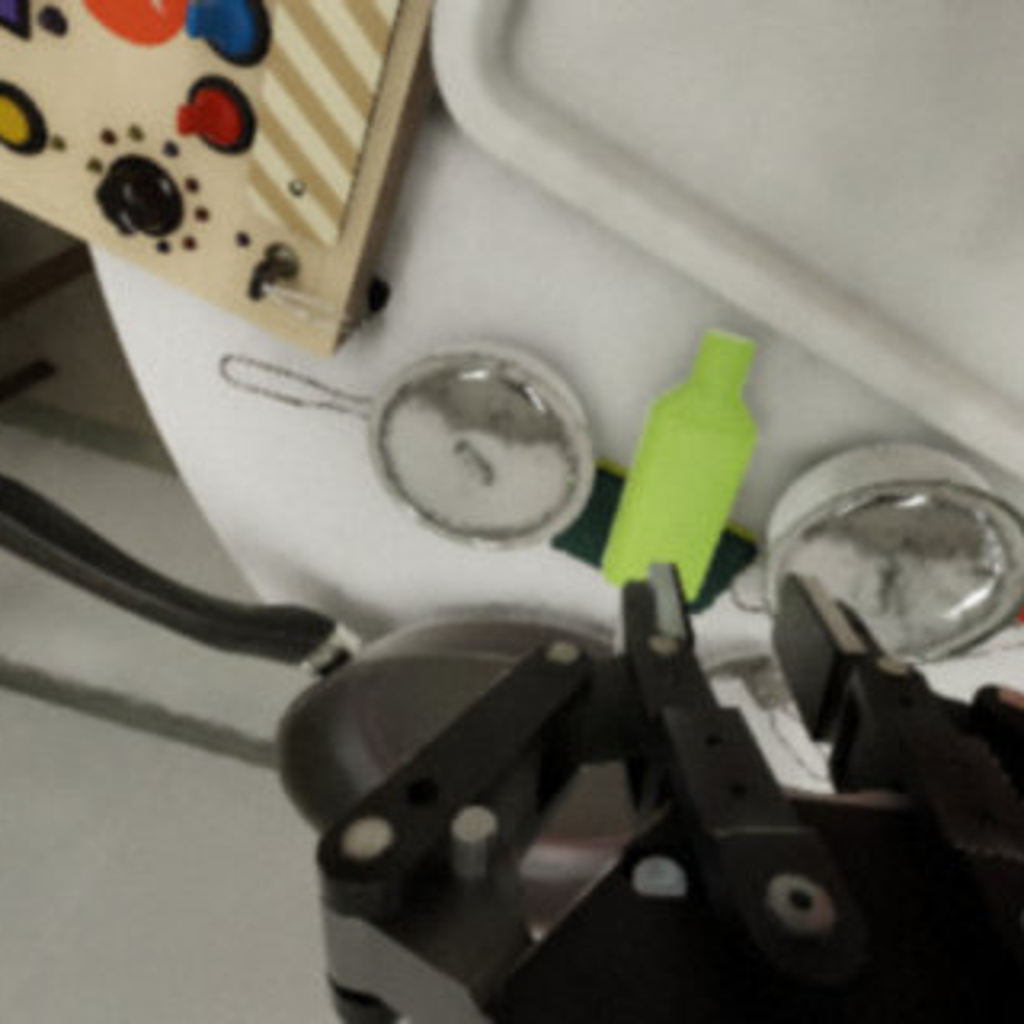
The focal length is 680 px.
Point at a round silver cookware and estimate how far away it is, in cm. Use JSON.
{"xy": [468, 427], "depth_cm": 27.6}
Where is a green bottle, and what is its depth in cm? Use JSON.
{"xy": [683, 504], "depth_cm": 26.8}
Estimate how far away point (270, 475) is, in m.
0.352
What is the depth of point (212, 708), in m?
0.956
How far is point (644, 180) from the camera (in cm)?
21.9
